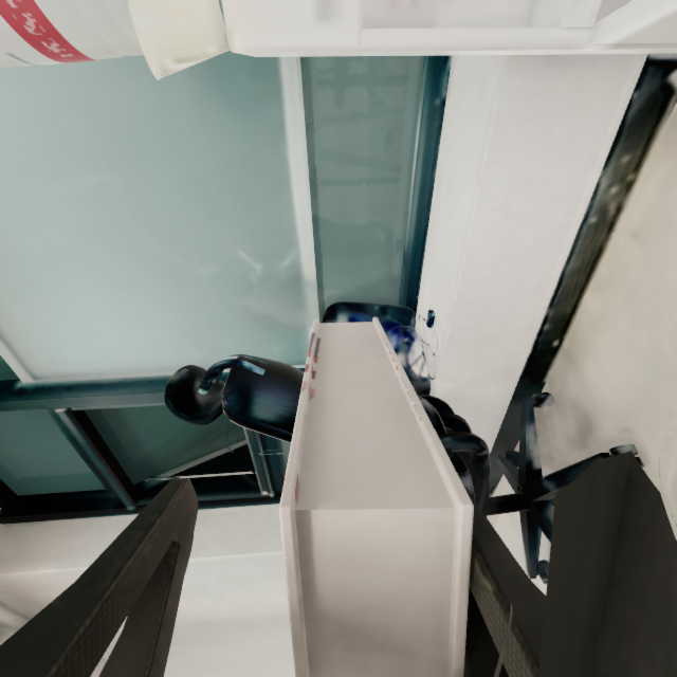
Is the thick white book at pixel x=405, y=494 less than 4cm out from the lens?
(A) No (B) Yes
A
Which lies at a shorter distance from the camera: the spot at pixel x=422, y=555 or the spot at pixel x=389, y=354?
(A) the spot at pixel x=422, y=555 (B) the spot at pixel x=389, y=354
A
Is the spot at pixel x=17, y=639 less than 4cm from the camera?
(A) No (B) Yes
A
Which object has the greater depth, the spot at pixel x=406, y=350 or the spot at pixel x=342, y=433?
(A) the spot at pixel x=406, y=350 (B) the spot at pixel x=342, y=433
A
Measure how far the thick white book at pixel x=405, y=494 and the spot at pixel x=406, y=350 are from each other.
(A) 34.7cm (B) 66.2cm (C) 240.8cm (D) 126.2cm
D
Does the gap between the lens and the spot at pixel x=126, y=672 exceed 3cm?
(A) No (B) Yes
B
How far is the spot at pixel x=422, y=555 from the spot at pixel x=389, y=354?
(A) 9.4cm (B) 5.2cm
A
